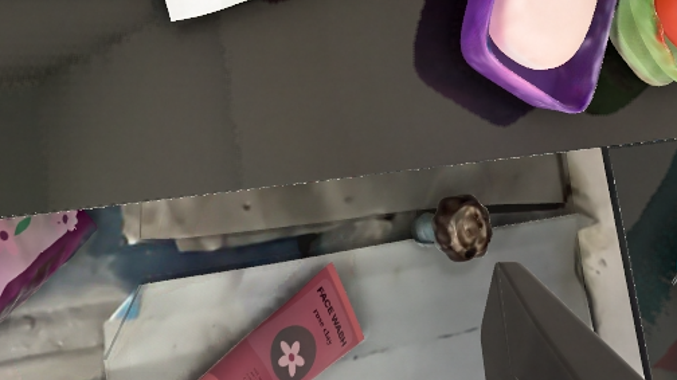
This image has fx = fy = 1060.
[INFO] end effector tip to the spot at (324, 7) distance (cm): 37.3
[INFO] TCP lateral offset to the spot at (2, 152) (cm; positive means right): -7.5
[INFO] jaw tips to the spot at (2, 152) forward along the gripper's pointing direction (cm): 22.1
